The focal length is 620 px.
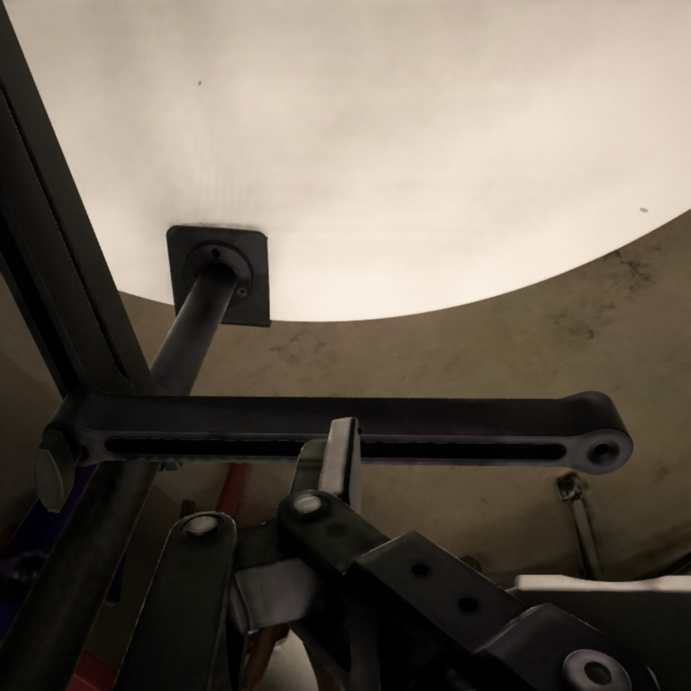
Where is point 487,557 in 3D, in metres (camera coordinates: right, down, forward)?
(0.401, 0.599, 1.743)

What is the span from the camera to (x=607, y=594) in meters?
0.09

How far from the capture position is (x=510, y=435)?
0.815 feet

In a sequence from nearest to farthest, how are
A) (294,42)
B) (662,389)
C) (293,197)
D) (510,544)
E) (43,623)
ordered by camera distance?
(43,623) < (294,42) < (293,197) < (662,389) < (510,544)

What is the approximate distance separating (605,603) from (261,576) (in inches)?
2.16

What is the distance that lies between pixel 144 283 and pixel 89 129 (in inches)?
4.82

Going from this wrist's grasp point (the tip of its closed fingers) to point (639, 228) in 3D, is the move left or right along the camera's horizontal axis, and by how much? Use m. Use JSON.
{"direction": "right", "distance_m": 0.169}

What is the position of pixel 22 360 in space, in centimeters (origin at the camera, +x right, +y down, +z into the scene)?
(-74.6, 3.4, 142.2)

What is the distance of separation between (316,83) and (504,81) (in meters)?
0.12

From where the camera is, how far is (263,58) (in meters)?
0.40

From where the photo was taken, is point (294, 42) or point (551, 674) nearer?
point (551, 674)

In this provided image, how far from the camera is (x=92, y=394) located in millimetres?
272

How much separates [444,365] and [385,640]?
4.311 ft

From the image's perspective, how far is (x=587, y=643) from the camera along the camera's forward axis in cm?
7.1

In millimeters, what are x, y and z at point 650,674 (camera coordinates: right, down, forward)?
(33, 36, 67)

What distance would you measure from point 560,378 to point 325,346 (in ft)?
1.76

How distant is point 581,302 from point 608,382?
9.05 inches

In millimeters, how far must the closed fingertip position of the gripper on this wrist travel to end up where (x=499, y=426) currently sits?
88

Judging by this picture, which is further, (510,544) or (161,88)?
(510,544)

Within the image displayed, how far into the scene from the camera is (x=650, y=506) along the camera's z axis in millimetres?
1607

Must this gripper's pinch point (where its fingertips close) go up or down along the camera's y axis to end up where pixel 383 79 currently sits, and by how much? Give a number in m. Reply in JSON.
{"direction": "up", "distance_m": 0.197}

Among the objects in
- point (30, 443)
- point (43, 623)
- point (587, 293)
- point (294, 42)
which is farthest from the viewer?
point (30, 443)

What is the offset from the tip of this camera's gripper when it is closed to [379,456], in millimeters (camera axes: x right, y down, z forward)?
(-32, 24, 92)

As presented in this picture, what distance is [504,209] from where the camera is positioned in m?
0.45

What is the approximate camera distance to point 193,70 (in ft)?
1.33

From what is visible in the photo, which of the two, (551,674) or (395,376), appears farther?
(395,376)

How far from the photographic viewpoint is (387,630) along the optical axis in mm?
90
